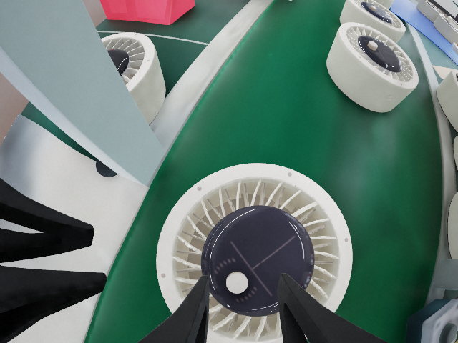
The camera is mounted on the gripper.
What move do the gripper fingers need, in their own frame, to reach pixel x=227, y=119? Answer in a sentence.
Pixel x=227, y=119 is 0.009 m left, 0.063 m up and 0.180 m forward.
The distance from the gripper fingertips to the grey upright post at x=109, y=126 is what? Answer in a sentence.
The grey upright post at x=109, y=126 is 0.126 m away.
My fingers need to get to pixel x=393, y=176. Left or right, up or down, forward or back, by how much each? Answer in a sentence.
0.210 m right, 0.006 m up and 0.137 m forward to get there.
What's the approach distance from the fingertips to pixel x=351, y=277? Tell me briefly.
Roughly 0.065 m ahead of the tips.
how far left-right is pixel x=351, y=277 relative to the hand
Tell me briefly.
Roughly 0.126 m right for pixel x=351, y=277.
